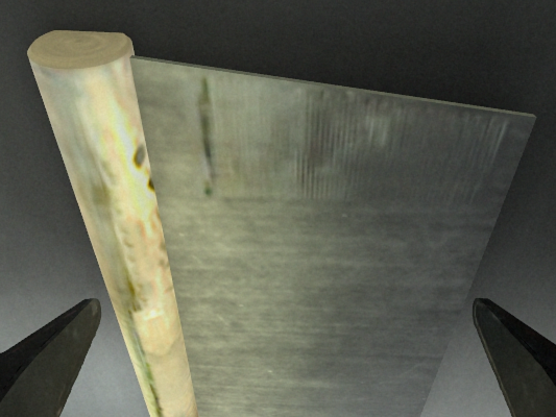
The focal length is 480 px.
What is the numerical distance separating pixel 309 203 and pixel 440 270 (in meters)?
0.038

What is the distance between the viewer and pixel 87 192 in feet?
0.315

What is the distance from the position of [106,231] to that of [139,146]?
2.1cm

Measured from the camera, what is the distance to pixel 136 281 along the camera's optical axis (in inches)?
4.49

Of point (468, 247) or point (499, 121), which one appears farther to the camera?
point (468, 247)

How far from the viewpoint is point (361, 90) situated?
8.6 centimetres

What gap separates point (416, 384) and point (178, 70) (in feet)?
0.396

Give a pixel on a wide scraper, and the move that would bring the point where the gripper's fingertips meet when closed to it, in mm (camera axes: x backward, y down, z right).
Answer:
(325, 205), offset (33, -22, 8)

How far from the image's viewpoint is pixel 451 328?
0.131 metres

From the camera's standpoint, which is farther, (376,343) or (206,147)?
(376,343)

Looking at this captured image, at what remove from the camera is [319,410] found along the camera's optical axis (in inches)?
6.53

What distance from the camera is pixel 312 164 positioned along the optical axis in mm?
97

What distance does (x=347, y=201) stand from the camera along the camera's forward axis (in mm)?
103

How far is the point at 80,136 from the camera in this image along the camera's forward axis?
0.087 m

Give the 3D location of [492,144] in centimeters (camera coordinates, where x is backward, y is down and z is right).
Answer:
(-9.1, -1.2, 4.1)

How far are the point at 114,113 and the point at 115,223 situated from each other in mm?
26

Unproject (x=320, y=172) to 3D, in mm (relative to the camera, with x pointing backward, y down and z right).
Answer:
(-98, -7, 9)

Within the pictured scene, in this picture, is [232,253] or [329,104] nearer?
[329,104]
